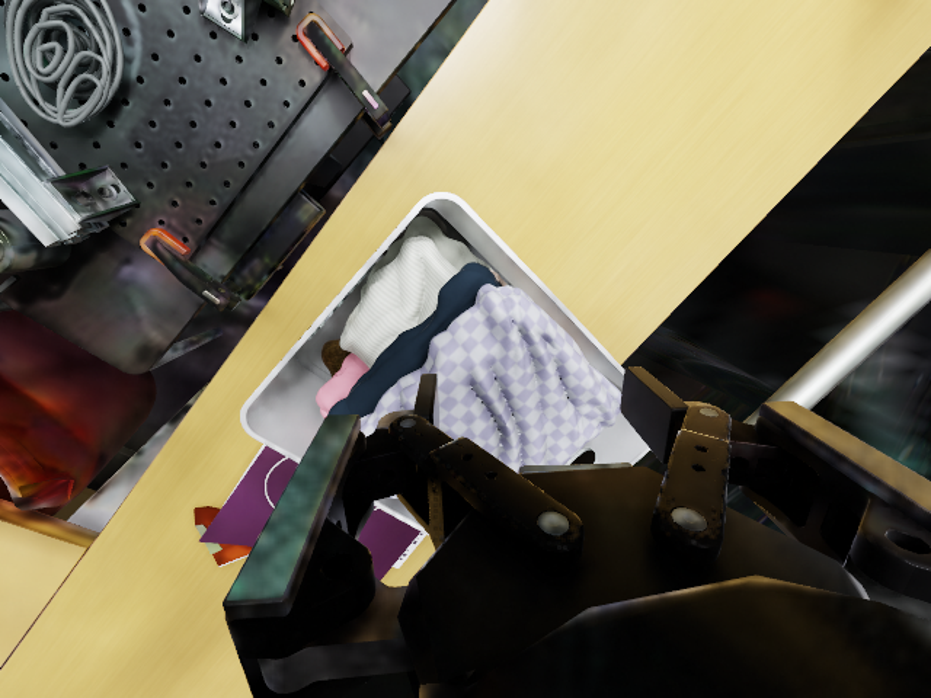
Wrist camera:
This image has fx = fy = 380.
gripper aim correction toward the spot at pixel (594, 77) (m) ... 0.131 to the right, then 0.222 up
finger-to-spot at pixel (502, 170) gap (m) ... 0.369
Wrist image vertical direction from the tool axis for the spot at pixel (405, 518) ... down
left/right shift for the spot at pixel (405, 518) (m) ... 0.092 to the left
the spot at pixel (594, 77) depth value (m) ... 0.441
